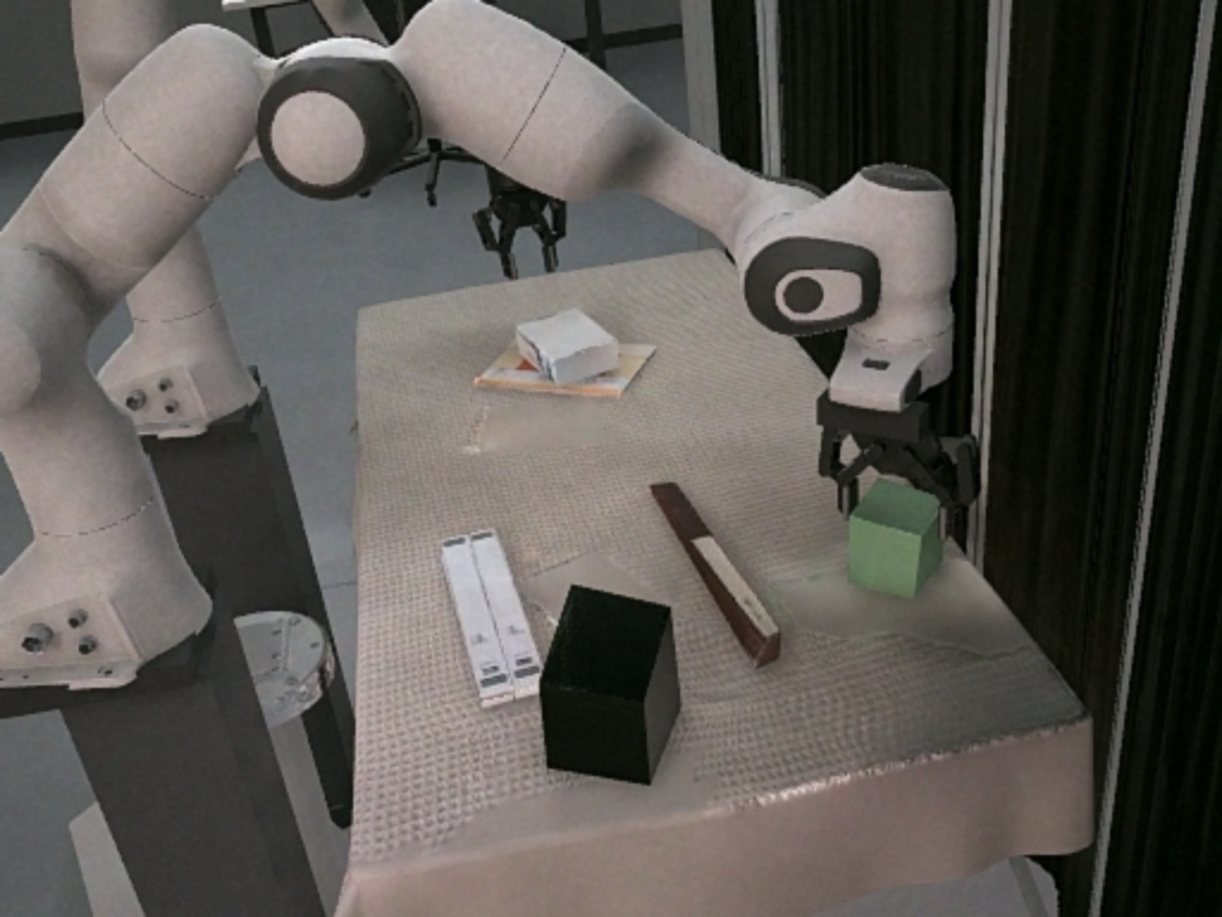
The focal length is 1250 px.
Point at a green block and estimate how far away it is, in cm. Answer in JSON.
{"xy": [877, 531], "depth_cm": 115.7}
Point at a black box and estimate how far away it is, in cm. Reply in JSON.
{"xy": [600, 636], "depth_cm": 100.1}
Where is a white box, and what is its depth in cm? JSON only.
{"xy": [564, 357], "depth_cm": 160.0}
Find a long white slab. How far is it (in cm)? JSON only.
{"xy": [497, 631], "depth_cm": 116.3}
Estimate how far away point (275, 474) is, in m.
1.691
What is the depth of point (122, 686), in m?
1.154
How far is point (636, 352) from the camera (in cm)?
168.6
